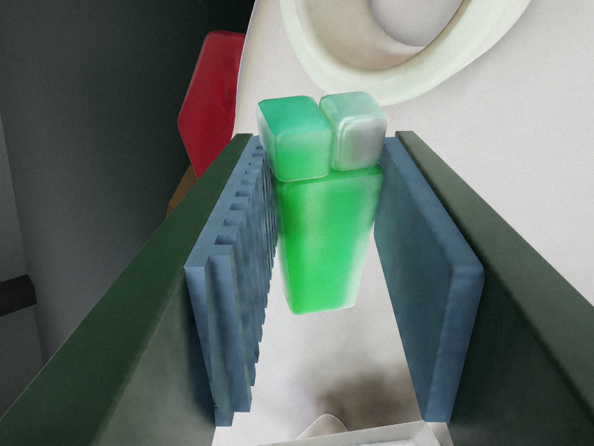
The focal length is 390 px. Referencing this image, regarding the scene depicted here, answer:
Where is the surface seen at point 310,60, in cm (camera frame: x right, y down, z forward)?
(0.6, -7.5, 17.9)

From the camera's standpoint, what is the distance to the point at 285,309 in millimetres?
350

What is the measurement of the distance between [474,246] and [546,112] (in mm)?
173

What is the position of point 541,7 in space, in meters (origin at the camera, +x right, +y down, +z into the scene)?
(0.104, -0.092, 0.166)

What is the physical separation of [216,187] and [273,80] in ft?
0.831

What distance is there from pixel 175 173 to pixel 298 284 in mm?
1944

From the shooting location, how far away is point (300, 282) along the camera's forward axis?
0.103 m

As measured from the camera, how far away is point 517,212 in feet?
0.637

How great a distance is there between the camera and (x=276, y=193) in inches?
2.91

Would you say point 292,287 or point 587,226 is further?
point 587,226

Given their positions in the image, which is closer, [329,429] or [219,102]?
[329,429]

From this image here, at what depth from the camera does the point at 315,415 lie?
14.26 inches

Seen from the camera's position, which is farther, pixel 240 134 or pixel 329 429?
pixel 329 429

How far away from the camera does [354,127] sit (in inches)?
2.46

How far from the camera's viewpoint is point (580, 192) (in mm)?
174

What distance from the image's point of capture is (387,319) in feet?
0.888

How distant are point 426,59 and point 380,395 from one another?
9.62 inches
